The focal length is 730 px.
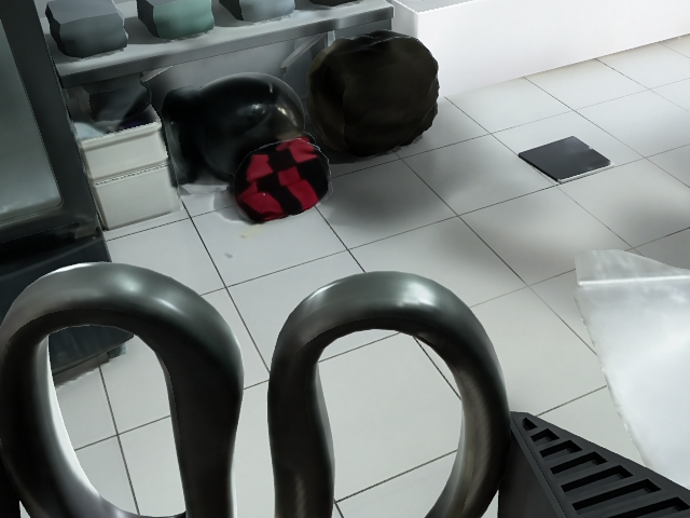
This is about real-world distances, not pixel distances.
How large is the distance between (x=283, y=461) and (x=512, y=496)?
0.038 meters

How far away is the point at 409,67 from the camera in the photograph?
1945 mm

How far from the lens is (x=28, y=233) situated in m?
1.242

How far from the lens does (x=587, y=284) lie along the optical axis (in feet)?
1.072

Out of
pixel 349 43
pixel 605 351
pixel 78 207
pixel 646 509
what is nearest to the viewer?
pixel 646 509

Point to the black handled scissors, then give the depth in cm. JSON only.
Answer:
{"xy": [177, 309], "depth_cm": 10.6}

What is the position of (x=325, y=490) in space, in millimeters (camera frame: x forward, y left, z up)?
(125, 3, -39)

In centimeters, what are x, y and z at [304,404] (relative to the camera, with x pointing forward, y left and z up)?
(11.3, 0.6, -2.2)

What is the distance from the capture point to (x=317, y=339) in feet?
0.346

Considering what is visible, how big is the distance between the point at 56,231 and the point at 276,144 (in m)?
0.670

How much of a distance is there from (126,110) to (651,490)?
1.746 meters

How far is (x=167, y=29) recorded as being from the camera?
5.247ft

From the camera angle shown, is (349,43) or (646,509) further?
(349,43)

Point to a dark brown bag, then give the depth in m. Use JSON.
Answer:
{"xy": [370, 91], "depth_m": 1.918}

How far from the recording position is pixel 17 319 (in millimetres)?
105

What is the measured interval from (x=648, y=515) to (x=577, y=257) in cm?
25.3

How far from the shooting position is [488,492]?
0.124 meters

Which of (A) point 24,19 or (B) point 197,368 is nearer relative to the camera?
(B) point 197,368

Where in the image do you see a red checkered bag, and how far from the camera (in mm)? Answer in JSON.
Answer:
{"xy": [292, 192], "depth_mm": 1823}

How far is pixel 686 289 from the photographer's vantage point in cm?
32.5

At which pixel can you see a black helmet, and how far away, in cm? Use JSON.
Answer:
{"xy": [256, 123], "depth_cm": 185.2}
